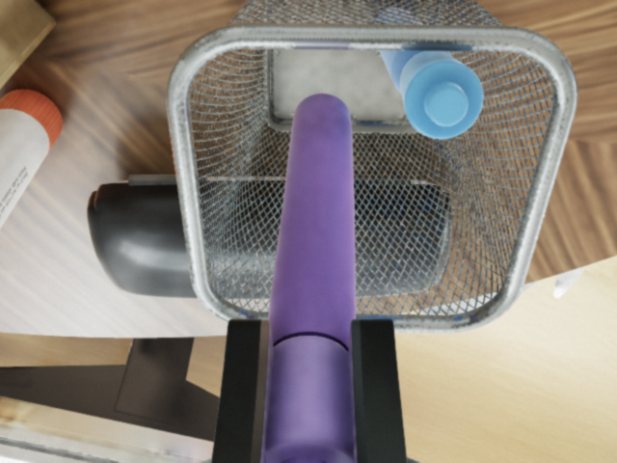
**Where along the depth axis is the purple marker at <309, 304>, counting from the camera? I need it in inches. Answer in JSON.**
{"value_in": 5}

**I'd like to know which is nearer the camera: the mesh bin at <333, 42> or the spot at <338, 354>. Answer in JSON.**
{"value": "spot at <338, 354>"}

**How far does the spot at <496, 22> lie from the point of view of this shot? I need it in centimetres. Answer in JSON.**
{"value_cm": 17}

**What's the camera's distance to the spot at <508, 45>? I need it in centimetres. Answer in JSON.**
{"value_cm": 15}

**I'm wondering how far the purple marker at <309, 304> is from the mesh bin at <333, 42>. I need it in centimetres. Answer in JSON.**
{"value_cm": 7}

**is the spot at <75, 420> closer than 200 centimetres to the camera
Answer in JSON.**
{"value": true}

